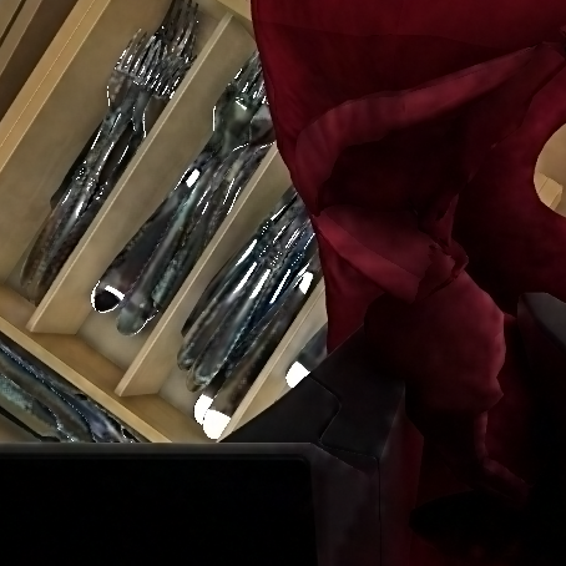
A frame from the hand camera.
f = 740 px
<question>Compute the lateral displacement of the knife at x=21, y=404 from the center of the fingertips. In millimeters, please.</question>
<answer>246 left</answer>
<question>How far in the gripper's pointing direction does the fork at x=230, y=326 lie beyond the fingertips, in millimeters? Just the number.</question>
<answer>277</answer>
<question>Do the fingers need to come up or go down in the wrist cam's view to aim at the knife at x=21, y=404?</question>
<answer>down</answer>
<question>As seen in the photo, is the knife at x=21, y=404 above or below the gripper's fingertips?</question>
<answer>below</answer>
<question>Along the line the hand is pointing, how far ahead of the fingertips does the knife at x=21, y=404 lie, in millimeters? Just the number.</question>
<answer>278</answer>
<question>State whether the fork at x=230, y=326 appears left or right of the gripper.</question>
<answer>left</answer>
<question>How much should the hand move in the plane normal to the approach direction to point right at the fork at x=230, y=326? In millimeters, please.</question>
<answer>110 left and 154 down</answer>
